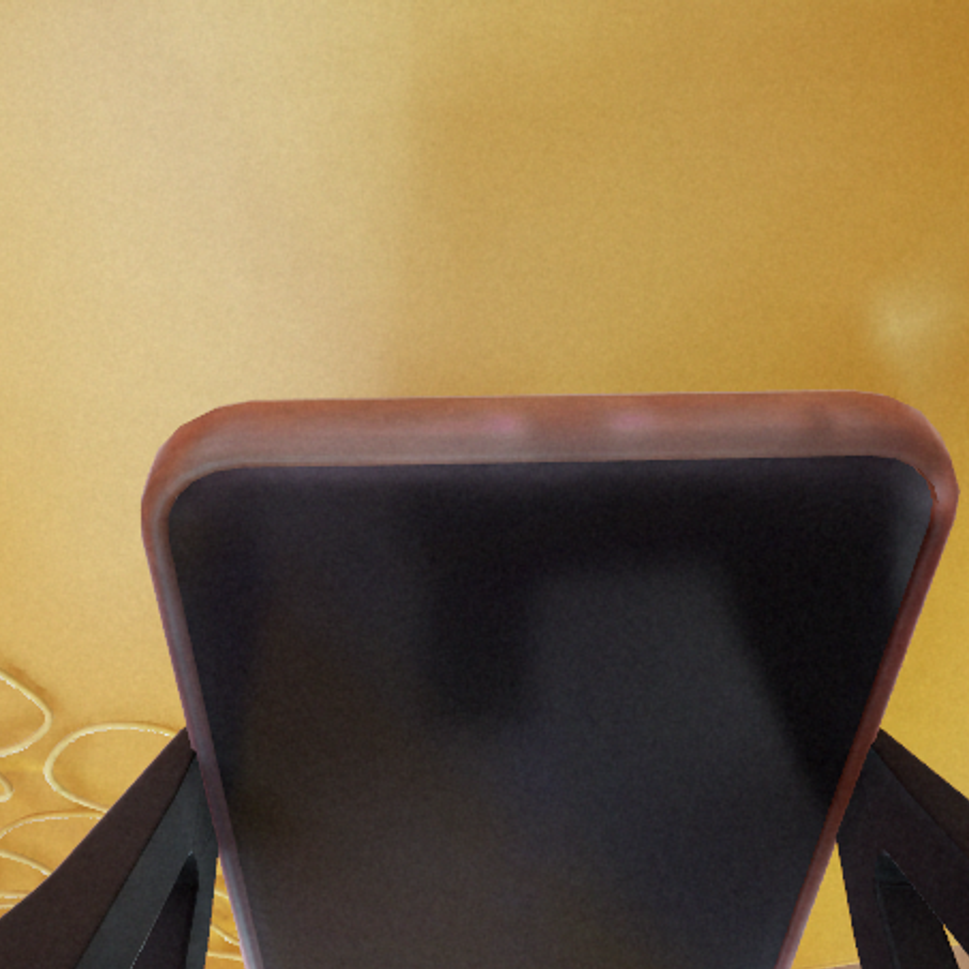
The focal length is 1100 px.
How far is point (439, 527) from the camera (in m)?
0.103
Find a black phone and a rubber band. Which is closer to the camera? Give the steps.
Black phone: at (471, 773), depth ≈ 12.8 cm
Rubber band: at (26, 689), depth ≈ 22.6 cm
Depths: 12.8 < 22.6
Closer to the camera: black phone
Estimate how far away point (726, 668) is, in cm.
11.7
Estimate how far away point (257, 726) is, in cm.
12.2
